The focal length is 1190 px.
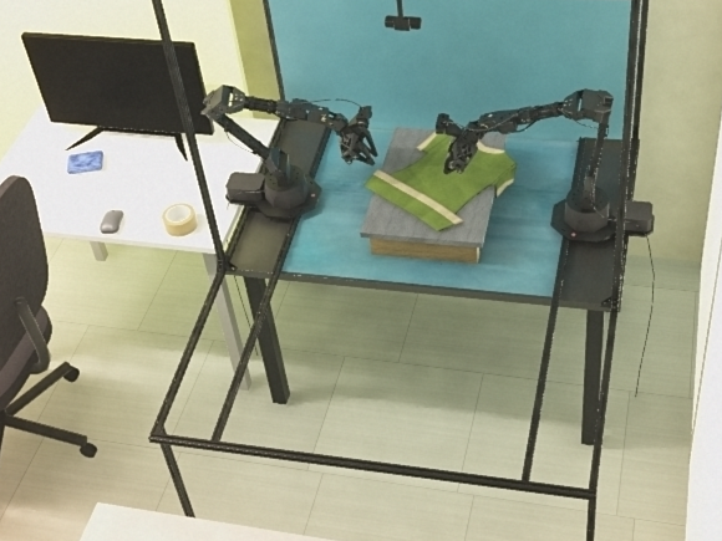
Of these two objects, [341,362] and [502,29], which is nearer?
[502,29]

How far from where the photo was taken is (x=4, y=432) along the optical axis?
164.17 inches

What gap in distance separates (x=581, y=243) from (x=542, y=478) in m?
0.81

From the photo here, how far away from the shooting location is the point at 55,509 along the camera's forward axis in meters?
3.92

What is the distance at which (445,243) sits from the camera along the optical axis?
3.42 m

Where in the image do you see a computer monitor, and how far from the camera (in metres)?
(71, 80), 3.934 metres

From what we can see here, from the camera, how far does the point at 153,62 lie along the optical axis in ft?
12.44

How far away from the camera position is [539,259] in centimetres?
347.3

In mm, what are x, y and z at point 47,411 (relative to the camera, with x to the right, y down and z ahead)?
(-1103, 495, 4218)

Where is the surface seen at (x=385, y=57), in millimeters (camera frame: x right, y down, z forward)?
(78, -684, 3802)

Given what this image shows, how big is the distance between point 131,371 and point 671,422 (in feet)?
6.22

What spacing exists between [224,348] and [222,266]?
2.845ft

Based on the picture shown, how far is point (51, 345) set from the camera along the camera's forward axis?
4444 mm

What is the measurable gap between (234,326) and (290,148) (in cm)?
62.2

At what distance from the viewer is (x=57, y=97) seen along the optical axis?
157.70 inches

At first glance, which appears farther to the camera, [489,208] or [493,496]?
[493,496]

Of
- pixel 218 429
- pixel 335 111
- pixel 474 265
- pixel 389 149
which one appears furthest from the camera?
pixel 335 111

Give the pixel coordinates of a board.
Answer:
(391,220)

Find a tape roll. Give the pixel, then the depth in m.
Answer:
(189, 223), 3.685 m

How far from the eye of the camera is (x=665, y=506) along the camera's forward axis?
3.69 metres

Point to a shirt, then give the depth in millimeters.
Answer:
[442,194], 3549 millimeters
